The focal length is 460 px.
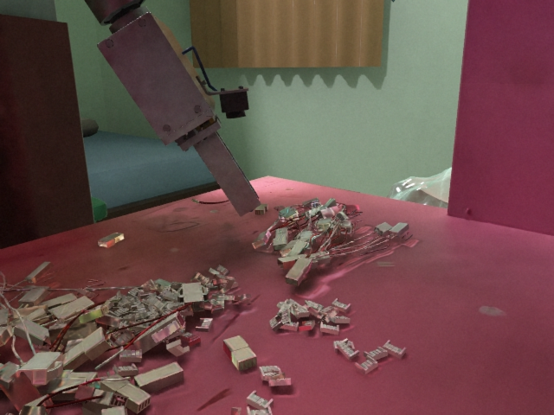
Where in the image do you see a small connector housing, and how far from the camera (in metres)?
[116,239], 0.445 metres

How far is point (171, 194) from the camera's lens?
2270 mm

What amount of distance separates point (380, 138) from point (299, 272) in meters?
1.815

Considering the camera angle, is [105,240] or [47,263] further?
[105,240]

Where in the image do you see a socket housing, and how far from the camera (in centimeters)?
(155, 377), 24.2 centimeters

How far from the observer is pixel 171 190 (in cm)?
227.0

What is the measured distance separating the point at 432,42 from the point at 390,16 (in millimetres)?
215

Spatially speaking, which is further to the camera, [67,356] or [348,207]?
[348,207]

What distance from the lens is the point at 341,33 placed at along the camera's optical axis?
6.497ft

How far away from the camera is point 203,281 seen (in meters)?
0.350

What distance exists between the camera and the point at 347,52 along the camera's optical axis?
2007 millimetres

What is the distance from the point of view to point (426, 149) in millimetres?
1943

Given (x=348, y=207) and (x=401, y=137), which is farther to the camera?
(x=401, y=137)

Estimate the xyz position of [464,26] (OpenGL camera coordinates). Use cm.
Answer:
(70.0, 67.8, -173.7)

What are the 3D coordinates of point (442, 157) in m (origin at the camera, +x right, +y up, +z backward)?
(0.680, 0.204, -1.906)

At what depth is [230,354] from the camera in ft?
0.868

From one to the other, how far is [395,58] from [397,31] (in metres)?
0.105

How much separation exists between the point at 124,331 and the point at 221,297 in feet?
0.225

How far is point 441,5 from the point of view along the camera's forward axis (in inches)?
69.73
